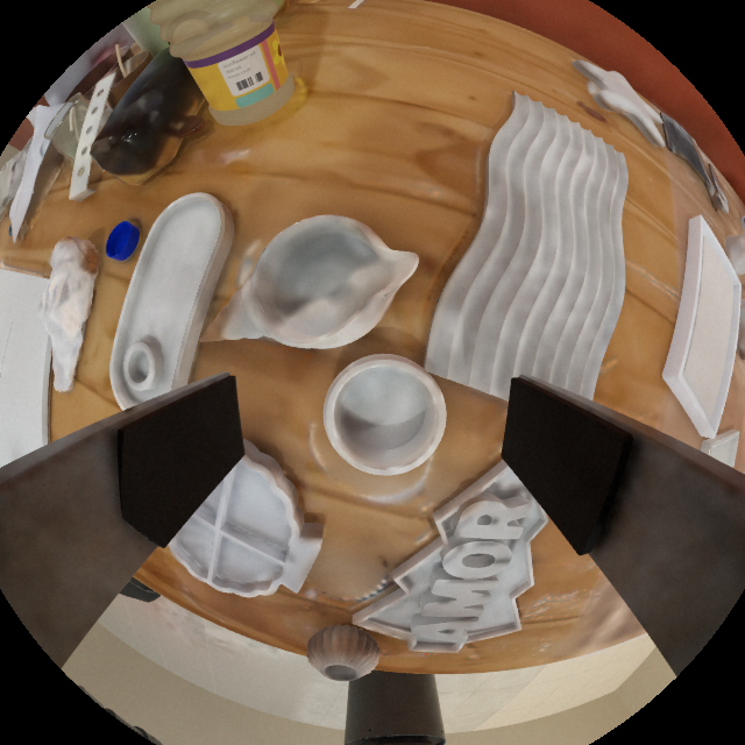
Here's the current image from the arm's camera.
Operator: Camera frame question: should the TCP go up or down to point at the white oval candle tray at (151,334)?
Robot: up
Operator: What's the forward offset of the small round white pot at (369,434) from the fingertips along the tool axis? (Unit: inches)
Robot: 2.3
Operator: how far in front of the tool tip is the white ribbed mini vase at (356,647), along the approach
(Unit: inches)
Robot: 0.5
Operator: Tell me which way, left or right, the TCP should go for the wavy tray at (538,196).
Robot: right
Operator: What distance is the white conch dish at (326,298) from the robot's fingertips? (Unit: inches)
Robot: 3.4
Operator: The crumpled white tissue, left of the hand or right of it?
Robot: left
Operator: How far to the side of the end effector does the small round white pot at (369,434) lie? (Unit: inches) Positive means right.
Robot: -0.1
Operator: What is the depth gap between the gripper fingertips and the wavy tray at (538,196), along the approach direction only? (Unit: inches)
Robot: 3.3
